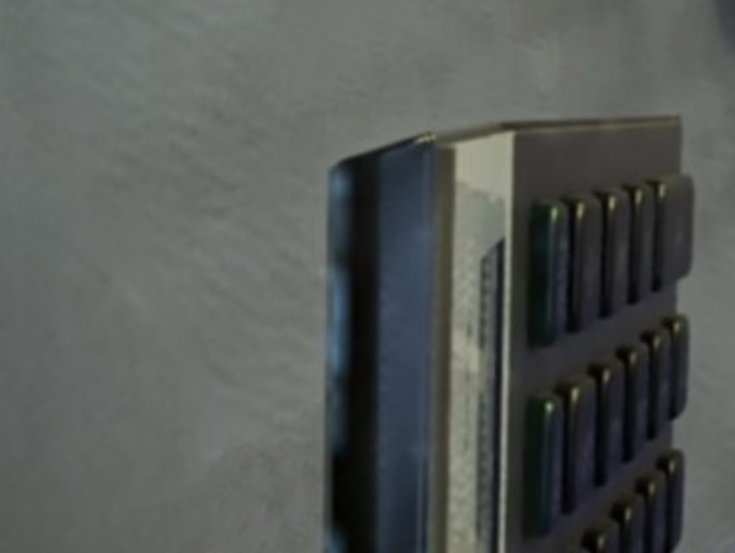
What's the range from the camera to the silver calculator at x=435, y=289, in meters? 0.110 m.
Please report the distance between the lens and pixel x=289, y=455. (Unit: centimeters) 33.4 cm.
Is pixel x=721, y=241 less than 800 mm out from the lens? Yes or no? Yes.
